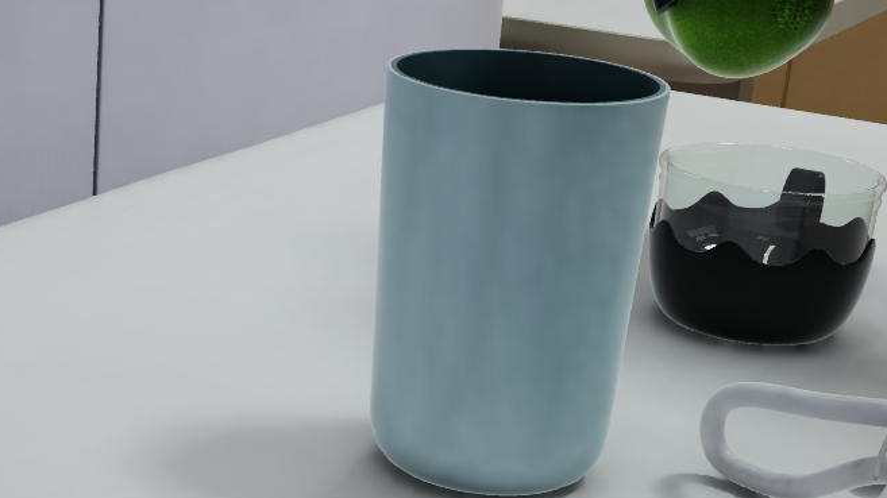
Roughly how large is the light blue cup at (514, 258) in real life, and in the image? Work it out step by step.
Actual size ≈ 12.2 cm
Edges: (496, 495), (530, 51)
Size in pixels = √((530 − 496)² + (495 − 51)²) = 445 px
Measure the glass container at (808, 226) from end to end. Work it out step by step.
Actual size ≈ 7.3 cm
Edges: (649, 227), (872, 260)
Size in pixels = √((872 − 649)² + (260 − 227)²) = 225 px
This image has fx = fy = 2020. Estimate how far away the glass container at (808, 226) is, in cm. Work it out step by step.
Distance = focal length × actual size / size in pixels = 2020 × 7.3 / 225 = 65.5 cm
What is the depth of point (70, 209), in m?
0.769
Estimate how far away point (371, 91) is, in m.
0.981
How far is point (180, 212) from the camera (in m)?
0.776
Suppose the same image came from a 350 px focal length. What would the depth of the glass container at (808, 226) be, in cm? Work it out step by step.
Distance = focal length × actual size / size in pixels = 350 × 7.3 / 225 = 11.4 cm
